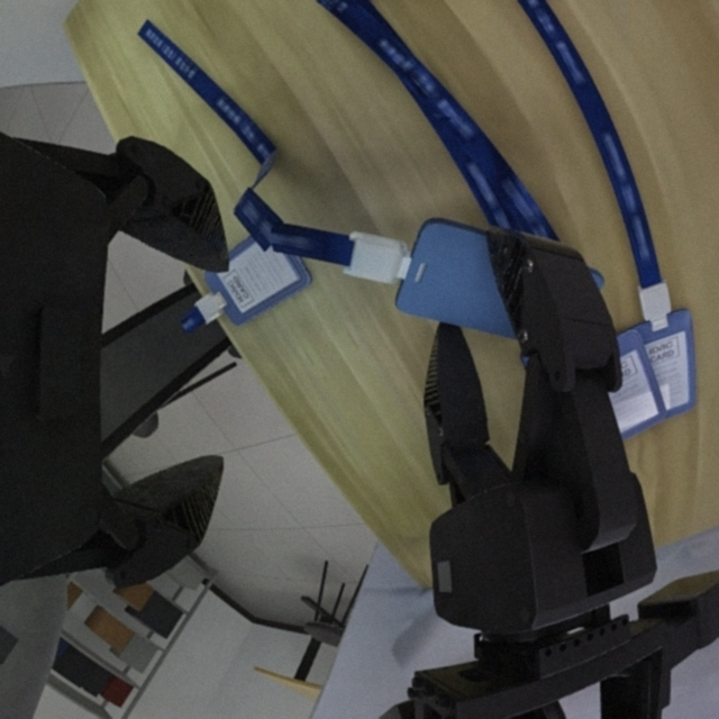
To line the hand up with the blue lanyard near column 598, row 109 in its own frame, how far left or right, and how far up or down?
Right 23.9 cm, up 17.9 cm
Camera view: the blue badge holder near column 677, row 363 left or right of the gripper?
Right
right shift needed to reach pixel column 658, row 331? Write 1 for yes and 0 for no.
1
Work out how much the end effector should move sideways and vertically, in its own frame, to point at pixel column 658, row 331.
Right 31.4 cm, up 2.7 cm
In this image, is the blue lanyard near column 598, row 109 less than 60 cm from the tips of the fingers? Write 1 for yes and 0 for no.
1
